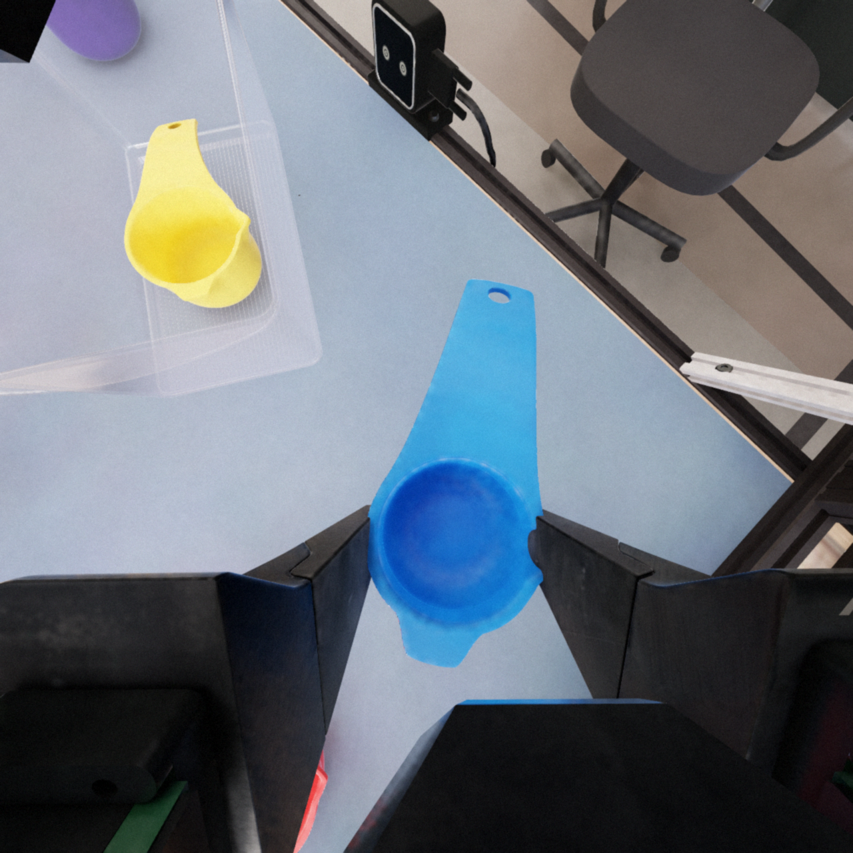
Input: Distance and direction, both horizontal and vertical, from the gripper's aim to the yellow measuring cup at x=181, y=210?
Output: The move is 174 mm to the left and 156 mm up.
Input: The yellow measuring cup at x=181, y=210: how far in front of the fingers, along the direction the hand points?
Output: Looks like 135 mm.
